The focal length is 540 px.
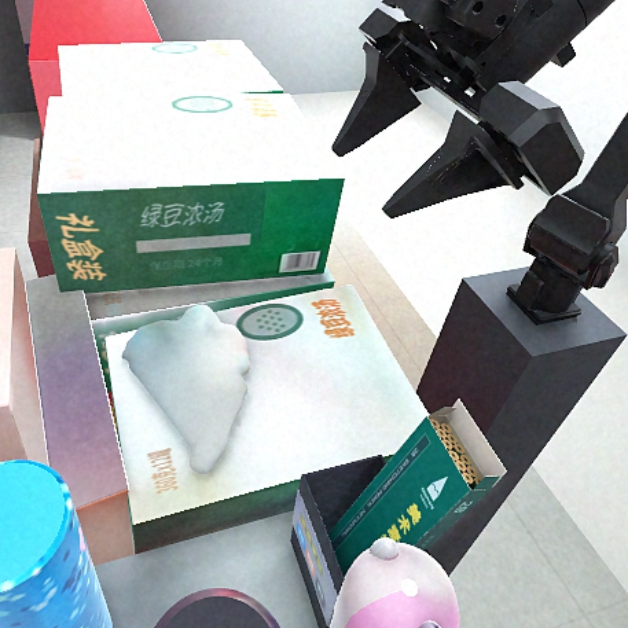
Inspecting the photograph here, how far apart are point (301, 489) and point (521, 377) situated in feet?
1.274

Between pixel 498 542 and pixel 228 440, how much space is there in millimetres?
1770

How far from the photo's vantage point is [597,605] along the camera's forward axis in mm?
1855

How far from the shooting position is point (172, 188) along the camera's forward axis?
0.476m

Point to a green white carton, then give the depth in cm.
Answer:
(132, 155), 50.3 cm

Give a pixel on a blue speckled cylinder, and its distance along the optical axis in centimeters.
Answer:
(7, 586), 23.1 centimeters

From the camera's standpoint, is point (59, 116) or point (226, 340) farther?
point (59, 116)

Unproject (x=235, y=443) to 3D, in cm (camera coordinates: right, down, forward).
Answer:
(-6.7, 10.6, 45.1)

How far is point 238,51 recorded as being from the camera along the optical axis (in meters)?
0.768

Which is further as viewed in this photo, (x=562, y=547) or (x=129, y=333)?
(x=562, y=547)

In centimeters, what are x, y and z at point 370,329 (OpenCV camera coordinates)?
(5.5, 1.4, 57.1)

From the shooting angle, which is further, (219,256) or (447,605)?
(219,256)

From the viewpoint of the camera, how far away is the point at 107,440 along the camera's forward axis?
0.428 m

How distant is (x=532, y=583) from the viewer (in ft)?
6.128

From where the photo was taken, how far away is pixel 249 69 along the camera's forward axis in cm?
72.0

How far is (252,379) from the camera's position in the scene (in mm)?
500

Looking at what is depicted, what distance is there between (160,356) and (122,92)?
0.352 meters

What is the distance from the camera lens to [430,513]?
0.335 m

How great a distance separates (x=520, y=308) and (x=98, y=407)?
0.518 meters

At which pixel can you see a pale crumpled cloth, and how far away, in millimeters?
(190, 371), 471 millimeters
